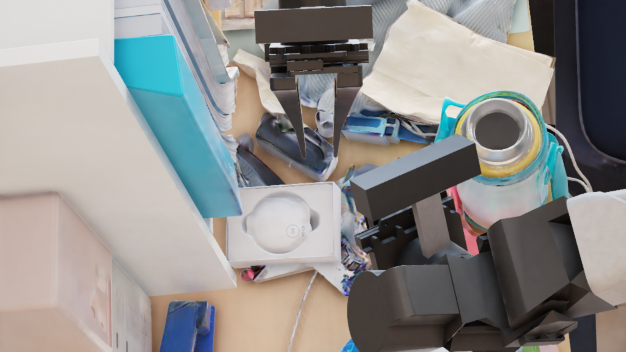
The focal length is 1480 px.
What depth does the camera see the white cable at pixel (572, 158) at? The distance from the camera to the white cable at pixel (572, 158) comes out to 4.8 feet.
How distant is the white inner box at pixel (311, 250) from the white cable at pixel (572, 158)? Taking depth into account, the white cable at pixel (572, 158) and the white inner box at pixel (311, 250) are 0.9 feet apart.
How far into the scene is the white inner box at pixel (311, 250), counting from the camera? Relative to the camera, the white inner box at pixel (311, 250) sits at a depth of 4.5 feet.
